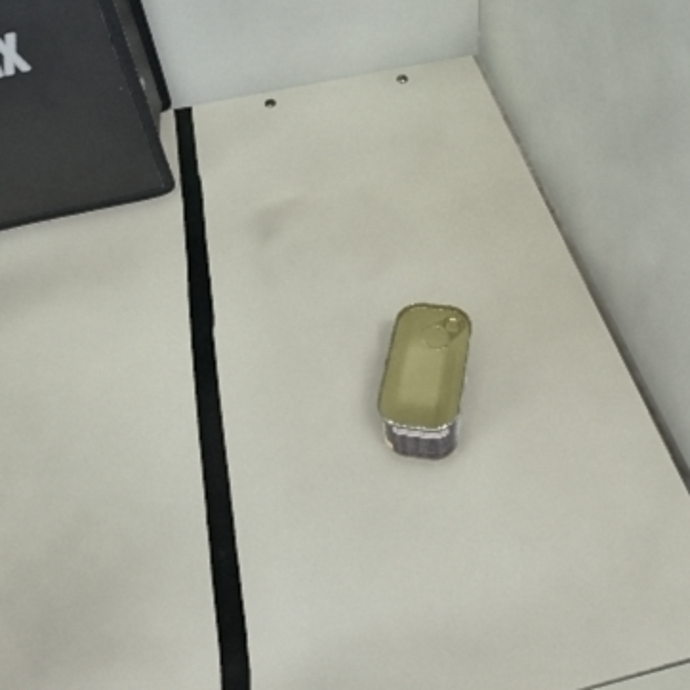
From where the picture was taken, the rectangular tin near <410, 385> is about 0.580 meters away.
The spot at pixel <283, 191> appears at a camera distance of 0.768 meters.
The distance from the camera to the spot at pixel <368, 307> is 0.681 meters.
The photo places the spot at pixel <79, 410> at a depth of 0.655 meters.
